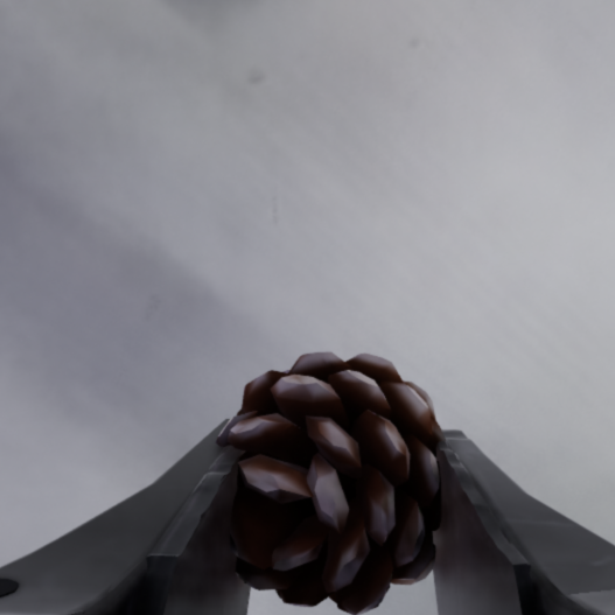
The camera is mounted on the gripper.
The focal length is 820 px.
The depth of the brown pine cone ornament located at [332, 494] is 4 inches.
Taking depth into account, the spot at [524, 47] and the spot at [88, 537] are 6 inches apart.
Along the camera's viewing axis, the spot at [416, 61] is 8 inches out.
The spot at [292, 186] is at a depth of 9 inches.
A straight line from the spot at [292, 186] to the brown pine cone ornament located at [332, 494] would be 5 inches long.
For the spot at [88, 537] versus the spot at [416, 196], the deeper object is the spot at [416, 196].
